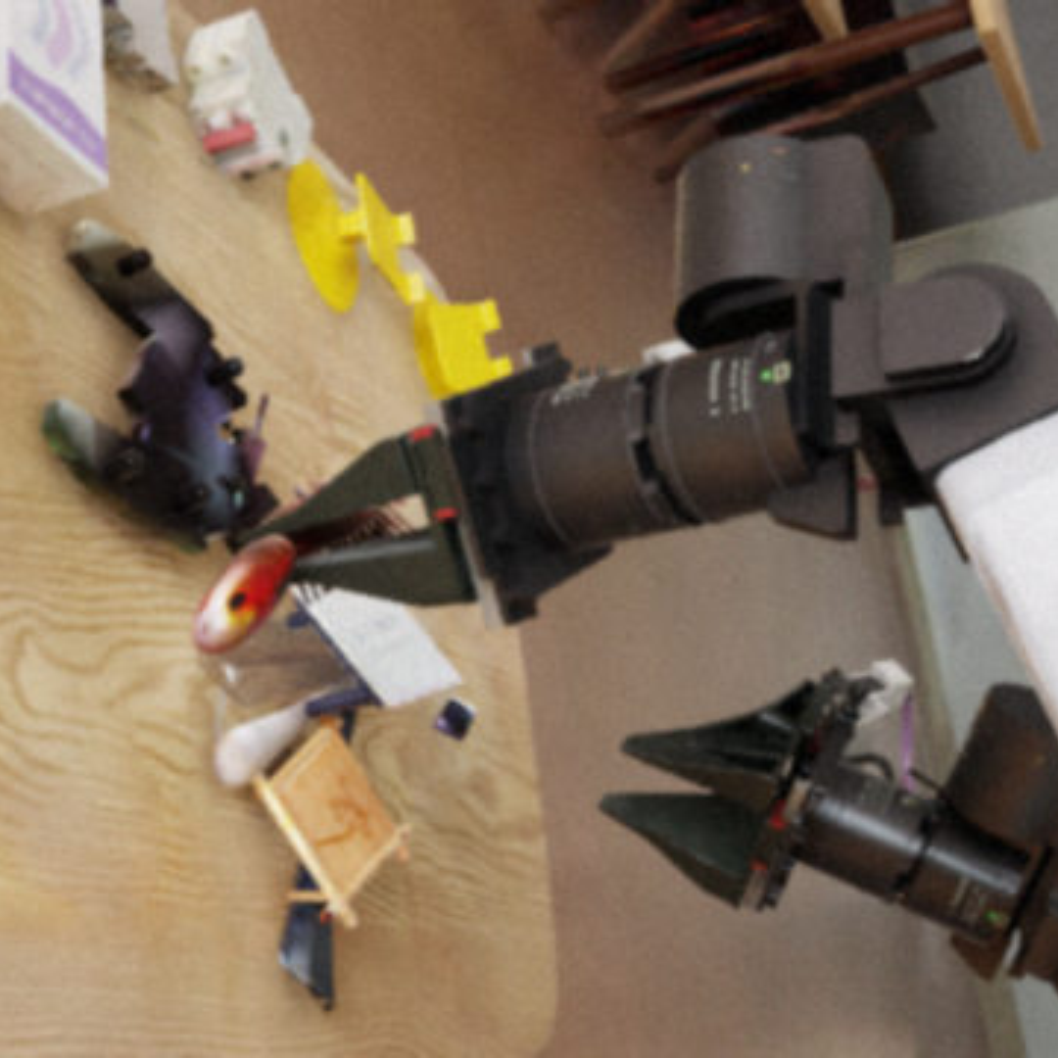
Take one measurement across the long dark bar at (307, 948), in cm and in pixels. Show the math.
True span ≈ 4.4 cm
Edge pixels: (307, 902), (307, 992)
Span in the image = 992 - 902 = 90 px
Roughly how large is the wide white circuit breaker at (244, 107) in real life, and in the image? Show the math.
True span ≈ 8.4 cm
Edge pixels: (204, 26), (276, 170)
Span in the image = sqrt((276 - 204)^2 + (170 - 26)^2) = 161 px
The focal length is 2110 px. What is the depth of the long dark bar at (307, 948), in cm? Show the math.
Depth = focal length * true span / span in the image = 2110 * 4.4 / 90 = 103.2 cm
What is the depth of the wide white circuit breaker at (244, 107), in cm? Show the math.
Depth = focal length * true span / span in the image = 2110 * 8.4 / 161 = 110.1 cm
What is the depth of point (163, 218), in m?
1.047
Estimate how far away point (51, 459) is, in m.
0.886
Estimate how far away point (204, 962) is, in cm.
90.2
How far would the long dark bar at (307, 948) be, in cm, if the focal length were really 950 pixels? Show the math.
Depth = focal length * true span / span in the image = 950 * 4.4 / 90 = 46.4 cm
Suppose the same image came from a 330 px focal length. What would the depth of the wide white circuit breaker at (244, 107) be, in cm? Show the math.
Depth = focal length * true span / span in the image = 330 * 8.4 / 161 = 17.2 cm
